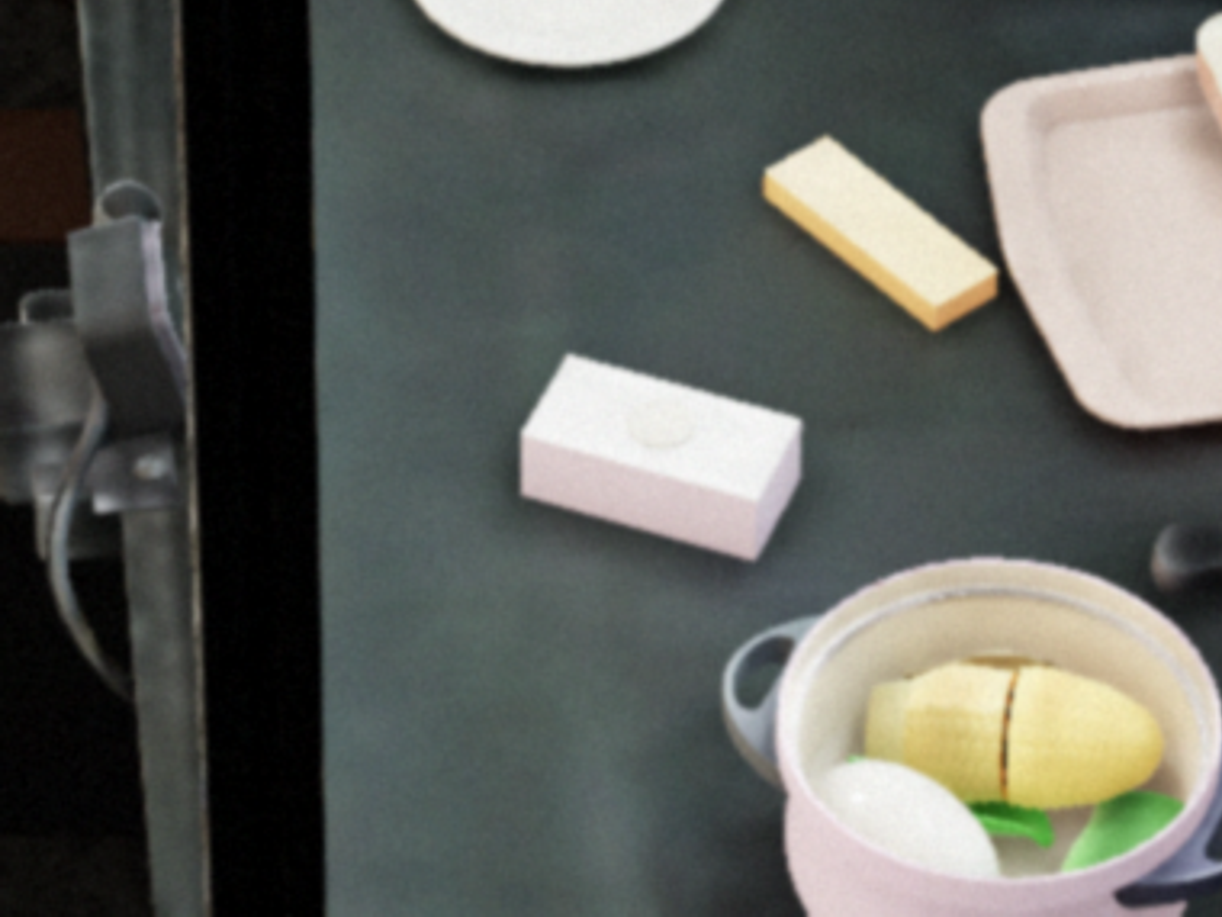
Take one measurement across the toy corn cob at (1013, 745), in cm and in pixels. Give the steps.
True span ≈ 7.1 cm
Edges: (875, 687), (1122, 791)
Span in pixels = √((1122 − 875)² + (791 − 687)²) = 268 px
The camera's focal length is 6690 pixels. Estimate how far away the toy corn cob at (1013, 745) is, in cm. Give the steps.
Depth = focal length × true span ÷ span in pixels = 6690 × 7.1 ÷ 268 = 177.2 cm
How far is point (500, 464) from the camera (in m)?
1.861
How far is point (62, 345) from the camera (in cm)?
187.1
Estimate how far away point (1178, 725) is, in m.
1.751
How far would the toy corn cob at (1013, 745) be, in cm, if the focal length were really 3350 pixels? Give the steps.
Depth = focal length × true span ÷ span in pixels = 3350 × 7.1 ÷ 268 = 88.8 cm
